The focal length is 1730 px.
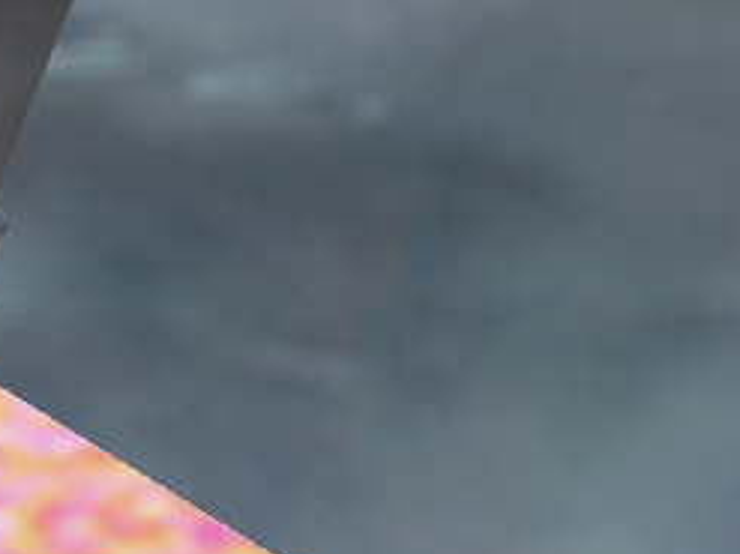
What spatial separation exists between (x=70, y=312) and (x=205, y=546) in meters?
0.149

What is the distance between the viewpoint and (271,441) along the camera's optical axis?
199 mm

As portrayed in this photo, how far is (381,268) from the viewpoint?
23.2cm

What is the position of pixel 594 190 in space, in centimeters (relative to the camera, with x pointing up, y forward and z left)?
(1.2, 25.4, -3.1)

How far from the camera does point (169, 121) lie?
0.262m

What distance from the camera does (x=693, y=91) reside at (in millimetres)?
283

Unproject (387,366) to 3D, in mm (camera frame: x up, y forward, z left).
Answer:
(-11, 214, -2)

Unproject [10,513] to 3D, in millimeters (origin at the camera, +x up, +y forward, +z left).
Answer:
(-10, 72, 15)

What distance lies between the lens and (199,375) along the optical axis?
8.21 inches

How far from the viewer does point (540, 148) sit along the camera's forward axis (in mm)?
264

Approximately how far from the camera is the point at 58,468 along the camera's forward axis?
0.075 meters

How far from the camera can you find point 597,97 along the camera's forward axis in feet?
0.915

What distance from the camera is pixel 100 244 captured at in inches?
9.12
